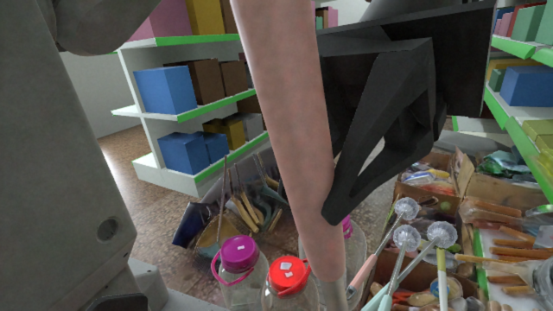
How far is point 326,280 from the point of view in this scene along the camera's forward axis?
0.474ft

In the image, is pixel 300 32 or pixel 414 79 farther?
pixel 414 79

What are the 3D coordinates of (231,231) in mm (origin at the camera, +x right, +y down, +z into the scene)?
(-229, 382, 1227)

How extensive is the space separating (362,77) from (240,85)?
5.882 ft

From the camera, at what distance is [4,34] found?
20.0 centimetres

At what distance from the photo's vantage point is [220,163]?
1710 mm

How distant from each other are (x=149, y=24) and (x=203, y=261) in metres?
1.17

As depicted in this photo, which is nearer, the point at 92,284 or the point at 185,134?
the point at 92,284

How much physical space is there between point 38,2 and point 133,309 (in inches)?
14.31

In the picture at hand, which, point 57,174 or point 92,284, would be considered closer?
point 57,174

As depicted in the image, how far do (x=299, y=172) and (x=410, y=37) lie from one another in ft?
0.29

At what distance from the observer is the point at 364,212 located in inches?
51.85

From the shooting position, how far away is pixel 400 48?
0.11m

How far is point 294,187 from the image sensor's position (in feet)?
0.35

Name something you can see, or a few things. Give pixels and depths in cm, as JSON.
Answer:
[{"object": "green handled toilet brush", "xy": [438, 231], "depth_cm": 87.6}]

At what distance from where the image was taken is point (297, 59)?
0.256 ft

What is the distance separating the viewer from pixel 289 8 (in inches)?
2.79

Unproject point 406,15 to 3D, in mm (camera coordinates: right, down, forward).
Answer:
(63, -68, 118)
